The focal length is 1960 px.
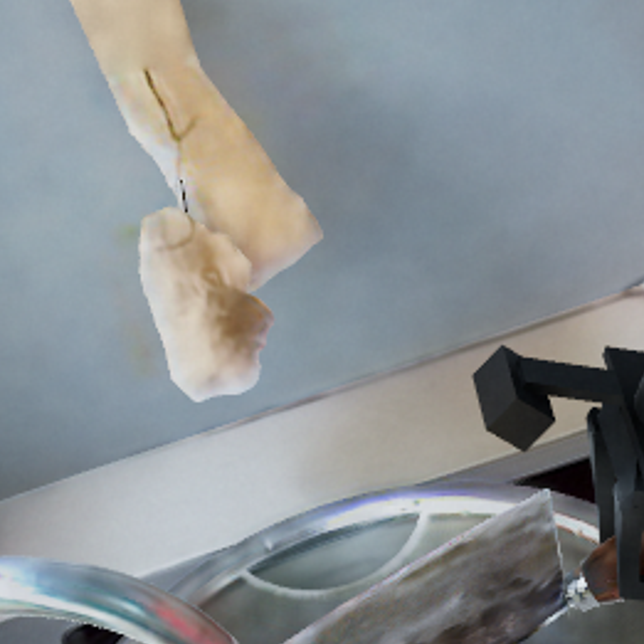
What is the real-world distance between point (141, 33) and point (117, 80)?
30 millimetres

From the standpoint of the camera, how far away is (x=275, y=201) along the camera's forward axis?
1127 mm

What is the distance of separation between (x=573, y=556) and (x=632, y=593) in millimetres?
184

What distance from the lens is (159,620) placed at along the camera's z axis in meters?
0.735

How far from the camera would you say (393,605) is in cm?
108.6

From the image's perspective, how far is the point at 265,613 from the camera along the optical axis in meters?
1.204

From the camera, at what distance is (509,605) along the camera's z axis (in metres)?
1.022

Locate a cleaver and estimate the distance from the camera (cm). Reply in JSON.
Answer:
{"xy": [403, 635], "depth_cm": 106.0}

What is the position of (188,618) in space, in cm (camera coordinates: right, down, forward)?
(-5.1, 11.2, 74.1)

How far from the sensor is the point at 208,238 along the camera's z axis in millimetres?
1113

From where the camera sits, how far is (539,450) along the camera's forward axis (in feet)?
3.943

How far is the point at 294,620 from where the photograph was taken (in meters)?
1.212

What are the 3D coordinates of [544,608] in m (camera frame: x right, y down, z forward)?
(0.114, 0.147, 1.002)
